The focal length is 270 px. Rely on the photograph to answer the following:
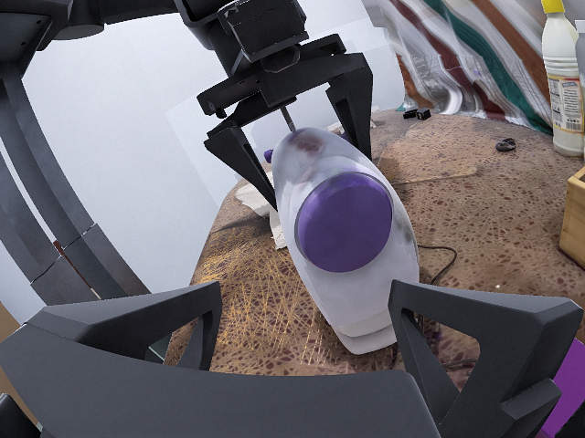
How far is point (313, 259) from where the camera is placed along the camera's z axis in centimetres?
13.7

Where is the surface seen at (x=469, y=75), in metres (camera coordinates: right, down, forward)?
(0.470, -0.383, 0.530)

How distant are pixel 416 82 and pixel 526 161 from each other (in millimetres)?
664

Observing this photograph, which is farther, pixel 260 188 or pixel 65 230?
pixel 65 230

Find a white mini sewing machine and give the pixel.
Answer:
(341, 221)

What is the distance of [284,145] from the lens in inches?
7.48

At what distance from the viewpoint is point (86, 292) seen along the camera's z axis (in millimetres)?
297

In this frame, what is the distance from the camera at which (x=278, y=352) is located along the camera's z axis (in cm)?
26.0

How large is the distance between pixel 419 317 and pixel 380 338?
0.125ft

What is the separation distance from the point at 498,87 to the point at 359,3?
0.734 meters

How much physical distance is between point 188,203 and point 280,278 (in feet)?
3.656

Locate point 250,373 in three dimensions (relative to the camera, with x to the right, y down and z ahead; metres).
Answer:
(-0.044, 0.164, 0.248)

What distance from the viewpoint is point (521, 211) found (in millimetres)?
253

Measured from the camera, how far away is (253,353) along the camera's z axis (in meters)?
0.272

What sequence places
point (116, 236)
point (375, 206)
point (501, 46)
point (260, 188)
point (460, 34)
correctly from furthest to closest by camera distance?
1. point (116, 236)
2. point (460, 34)
3. point (501, 46)
4. point (260, 188)
5. point (375, 206)

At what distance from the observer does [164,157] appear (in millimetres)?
1214

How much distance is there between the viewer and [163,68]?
999 millimetres

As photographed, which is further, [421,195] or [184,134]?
[184,134]
